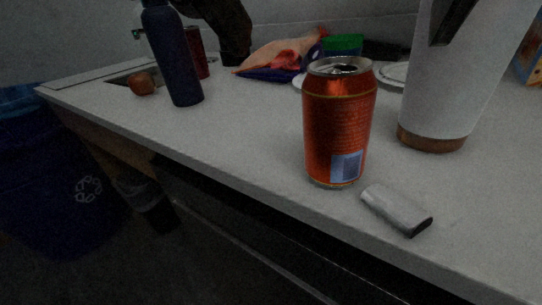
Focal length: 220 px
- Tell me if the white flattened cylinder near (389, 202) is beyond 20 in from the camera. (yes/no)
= No
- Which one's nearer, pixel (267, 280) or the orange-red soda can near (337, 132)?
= orange-red soda can near (337, 132)
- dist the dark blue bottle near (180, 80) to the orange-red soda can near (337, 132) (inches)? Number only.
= 15.1
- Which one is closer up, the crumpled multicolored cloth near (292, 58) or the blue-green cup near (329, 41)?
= blue-green cup
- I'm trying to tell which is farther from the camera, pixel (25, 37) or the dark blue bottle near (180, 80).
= pixel (25, 37)
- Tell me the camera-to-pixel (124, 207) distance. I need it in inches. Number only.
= 55.3
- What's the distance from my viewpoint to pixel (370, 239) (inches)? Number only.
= 7.4
